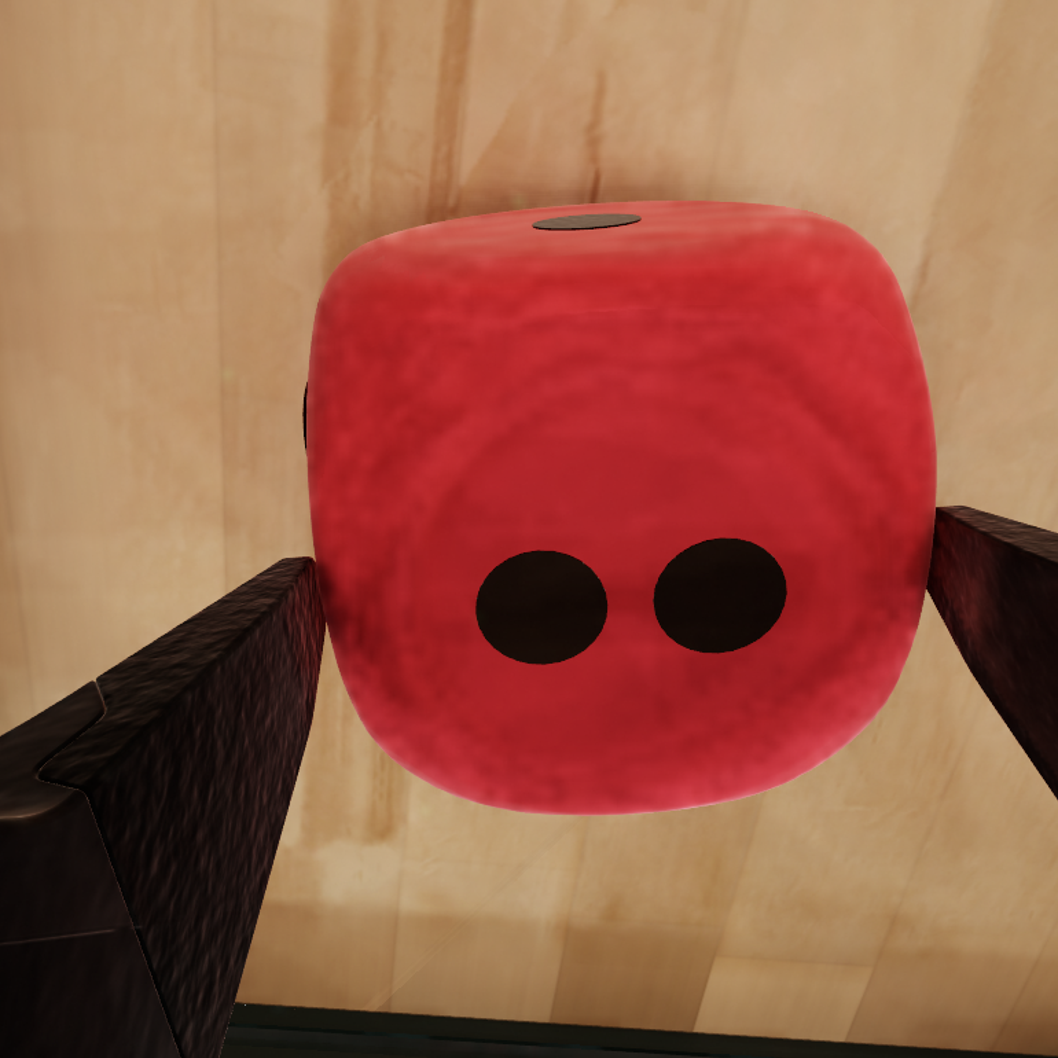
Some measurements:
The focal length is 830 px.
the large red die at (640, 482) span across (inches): 3.0
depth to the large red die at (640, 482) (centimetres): 9.6
